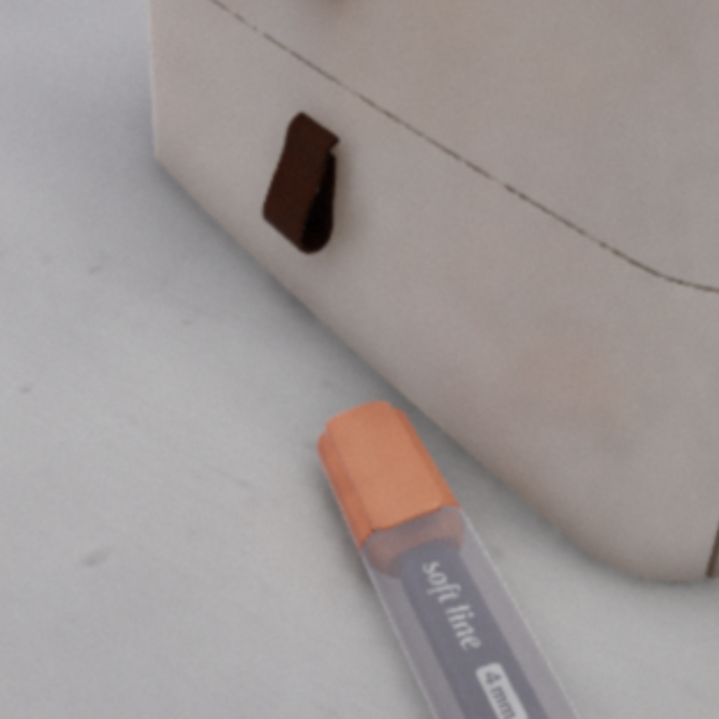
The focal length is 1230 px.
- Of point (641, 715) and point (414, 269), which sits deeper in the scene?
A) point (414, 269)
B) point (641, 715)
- A) point (414, 269)
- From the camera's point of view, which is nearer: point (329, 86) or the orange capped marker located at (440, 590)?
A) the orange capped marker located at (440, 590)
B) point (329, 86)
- A) the orange capped marker located at (440, 590)
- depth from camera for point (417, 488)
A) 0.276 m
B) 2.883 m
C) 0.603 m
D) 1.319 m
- A) 0.276 m
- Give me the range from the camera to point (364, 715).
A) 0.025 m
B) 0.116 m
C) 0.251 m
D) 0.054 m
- C) 0.251 m
